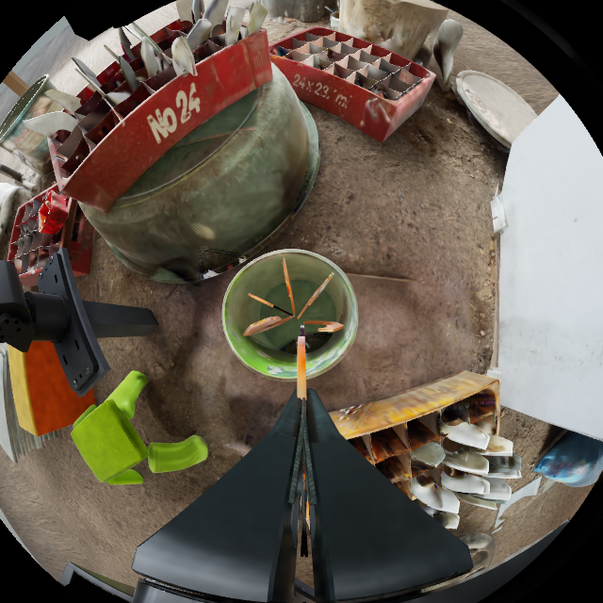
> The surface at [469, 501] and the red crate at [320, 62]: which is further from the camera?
the red crate at [320, 62]
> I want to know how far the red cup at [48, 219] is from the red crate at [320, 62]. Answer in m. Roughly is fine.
0.71 meters
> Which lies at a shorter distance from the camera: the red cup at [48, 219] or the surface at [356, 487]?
the surface at [356, 487]
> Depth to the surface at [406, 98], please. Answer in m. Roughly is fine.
0.37 meters
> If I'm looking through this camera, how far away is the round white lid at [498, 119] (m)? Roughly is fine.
0.39 meters
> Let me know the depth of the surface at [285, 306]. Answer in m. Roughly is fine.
0.46 meters
